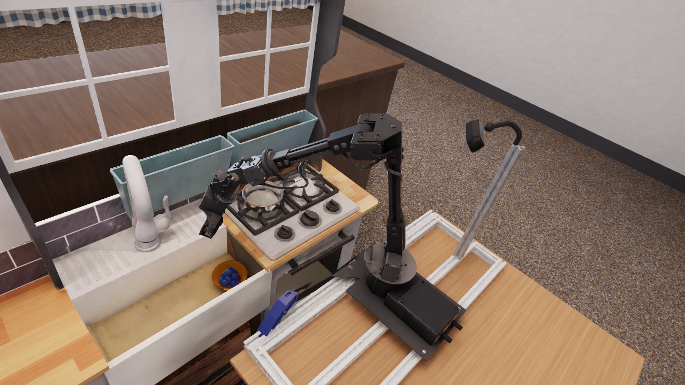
what's the real distance the tap lever at x=163, y=220 to the tap spout at x=136, y=185
Answer in a sentence.
=> Taking depth into account, the tap lever at x=163, y=220 and the tap spout at x=136, y=185 are 210 millimeters apart.
what's the real distance pixel x=240, y=363 to pixel x=562, y=245
Answer in a sentence.
=> Taking depth into account, pixel x=240, y=363 and pixel x=562, y=245 are 1749 millimeters apart.
what's the real distance pixel x=526, y=221 to pixel x=318, y=350
Answer in a sentence.
=> Taking depth into account, pixel x=526, y=221 and pixel x=318, y=350 are 1619 millimeters apart.
what's the real distance pixel x=310, y=356 to pixel x=613, y=265
Answer in a sentence.
=> Taking depth into account, pixel x=310, y=356 and pixel x=613, y=265 are 1768 millimeters apart.
Give the depth of the tap lever at x=163, y=220 relative to the camera. Answer in a sentence.
=> The distance from the camera to the tap lever at x=163, y=220 is 811 millimeters.
what is distance of the tap spout at x=136, y=185 to the camera
Answer in a sentence.
=> The tap spout at x=136, y=185 appears at a camera distance of 618 millimeters.
How much distance separates the camera from pixel x=526, y=221? Answer in a sentence.
=> The distance from the camera to pixel x=526, y=221 is 1984 millimeters.
